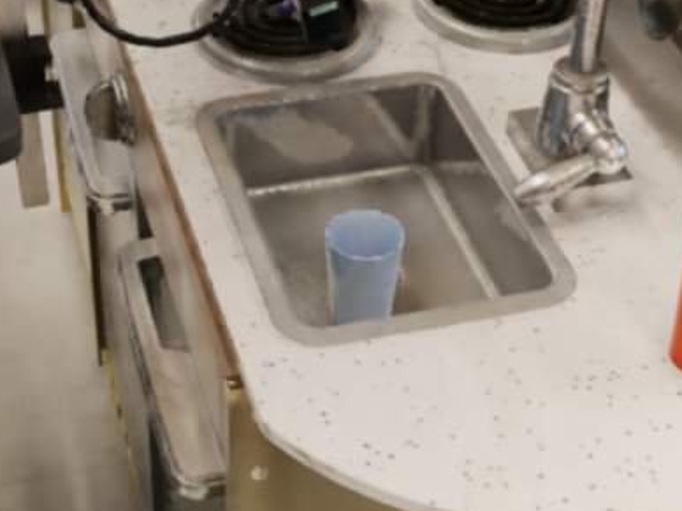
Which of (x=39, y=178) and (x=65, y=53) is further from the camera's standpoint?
(x=65, y=53)

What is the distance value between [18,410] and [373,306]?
2.416ft

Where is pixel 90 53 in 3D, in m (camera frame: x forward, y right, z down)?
(1.368, -0.211, -0.170)

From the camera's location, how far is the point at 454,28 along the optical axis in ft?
3.799

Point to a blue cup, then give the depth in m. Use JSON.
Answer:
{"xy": [378, 237], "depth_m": 1.021}

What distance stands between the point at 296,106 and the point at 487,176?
0.474 feet

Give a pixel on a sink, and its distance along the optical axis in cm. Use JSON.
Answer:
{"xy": [334, 146], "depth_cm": 112.6}

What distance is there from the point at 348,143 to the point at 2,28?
270 millimetres

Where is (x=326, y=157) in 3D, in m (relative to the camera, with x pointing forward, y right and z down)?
(1.129, -0.010, -0.068)

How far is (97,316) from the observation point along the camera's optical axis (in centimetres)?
165.4

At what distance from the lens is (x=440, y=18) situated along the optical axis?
116.6 cm

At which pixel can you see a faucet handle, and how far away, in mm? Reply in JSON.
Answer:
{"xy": [605, 151], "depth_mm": 981}

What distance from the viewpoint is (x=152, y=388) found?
106.4 centimetres

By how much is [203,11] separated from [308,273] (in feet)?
0.728

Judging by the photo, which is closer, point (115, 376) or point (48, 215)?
point (115, 376)

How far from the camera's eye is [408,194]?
1.135 metres

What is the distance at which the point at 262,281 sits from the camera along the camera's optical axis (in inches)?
37.49

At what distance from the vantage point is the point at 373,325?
0.925 meters

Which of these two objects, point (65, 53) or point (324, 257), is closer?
point (324, 257)

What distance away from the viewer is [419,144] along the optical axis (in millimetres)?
1145
